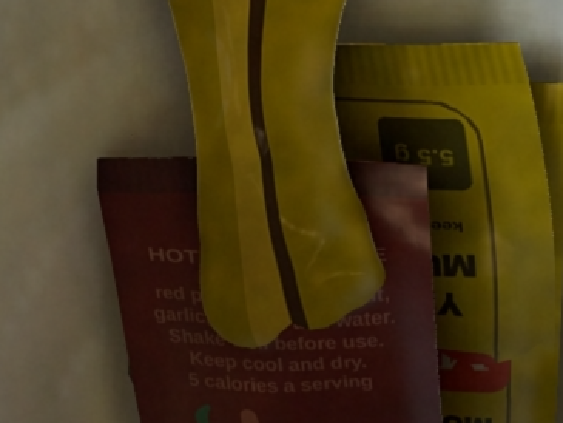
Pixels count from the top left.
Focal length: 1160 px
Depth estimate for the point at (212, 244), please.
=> Approximately 12.6 centimetres
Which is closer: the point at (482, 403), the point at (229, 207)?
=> The point at (229, 207)
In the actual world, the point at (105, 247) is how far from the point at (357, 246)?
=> Approximately 2.9 centimetres
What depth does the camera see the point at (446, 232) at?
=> Approximately 13.3 centimetres
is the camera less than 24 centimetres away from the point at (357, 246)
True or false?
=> True
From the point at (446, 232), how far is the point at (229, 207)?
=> Approximately 2.7 centimetres
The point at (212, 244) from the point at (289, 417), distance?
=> Approximately 2.4 centimetres
